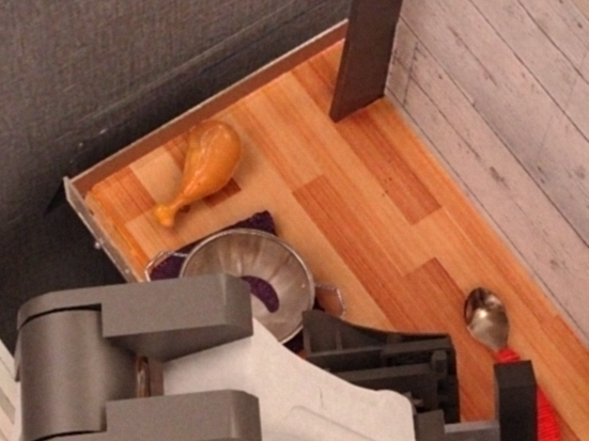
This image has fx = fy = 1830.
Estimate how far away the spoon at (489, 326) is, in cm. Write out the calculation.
True span ≈ 3.2 cm
Endpoints: (469, 333), (508, 321)
Span in the image = √((508 − 469)² + (333 − 321)²) = 41 px
Depth = focal length × true span / span in the image = 1830 × 3.2 / 41 = 142.8 cm
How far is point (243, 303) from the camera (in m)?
0.942
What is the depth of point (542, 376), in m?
1.370
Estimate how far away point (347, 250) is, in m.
1.411
